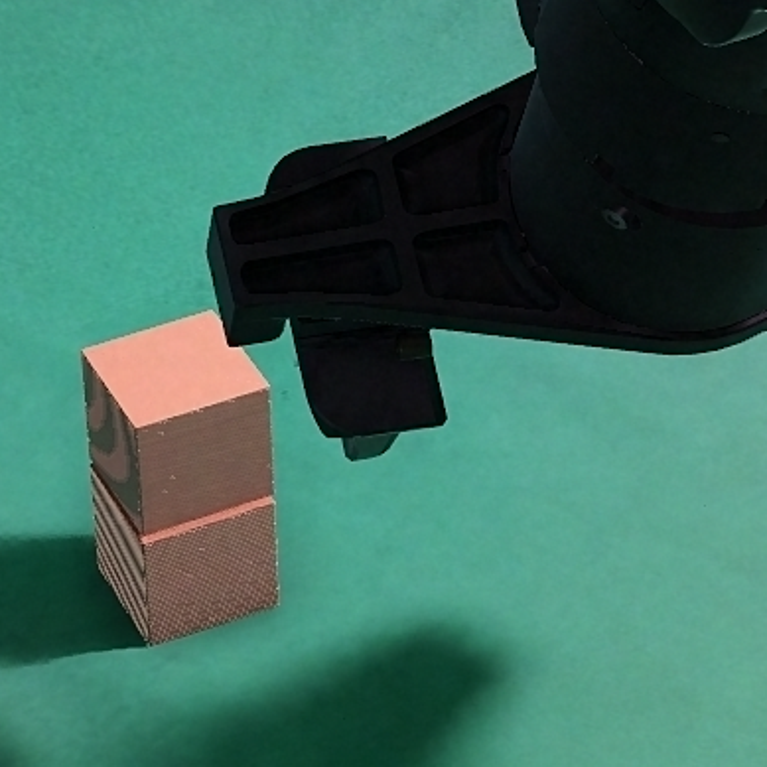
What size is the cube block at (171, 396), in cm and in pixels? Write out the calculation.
Actual size ≈ 4.1 cm
Endpoints: (151, 329), (208, 516)
Size in pixels = sqrt((208 - 151)^2 + (516 - 329)^2) = 195 px
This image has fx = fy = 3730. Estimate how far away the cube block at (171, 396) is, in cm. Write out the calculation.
Depth = focal length * actual size / size in pixels = 3730 * 4.1 / 195 = 78.4 cm
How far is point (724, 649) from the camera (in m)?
0.787
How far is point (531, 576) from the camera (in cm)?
80.9
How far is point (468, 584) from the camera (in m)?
0.808
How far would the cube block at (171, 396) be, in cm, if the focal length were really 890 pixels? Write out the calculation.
Depth = focal length * actual size / size in pixels = 890 * 4.1 / 195 = 18.7 cm
